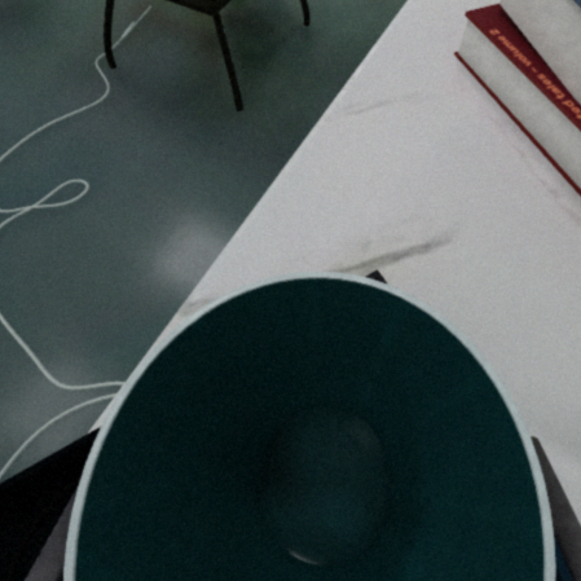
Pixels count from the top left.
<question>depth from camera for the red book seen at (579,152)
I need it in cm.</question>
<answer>around 23.8 centimeters</answer>
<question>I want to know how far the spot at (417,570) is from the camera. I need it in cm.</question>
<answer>around 13.1 centimeters</answer>
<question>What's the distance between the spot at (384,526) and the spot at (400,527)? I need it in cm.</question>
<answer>around 1.9 centimeters</answer>
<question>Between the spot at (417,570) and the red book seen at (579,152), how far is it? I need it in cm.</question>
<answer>around 25.4 centimeters</answer>
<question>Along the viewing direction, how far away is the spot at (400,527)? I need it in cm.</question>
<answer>around 16.3 centimeters</answer>
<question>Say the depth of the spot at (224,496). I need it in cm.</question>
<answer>around 15.7 centimeters</answer>
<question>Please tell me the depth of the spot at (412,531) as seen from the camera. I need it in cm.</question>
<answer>around 15.0 centimeters</answer>
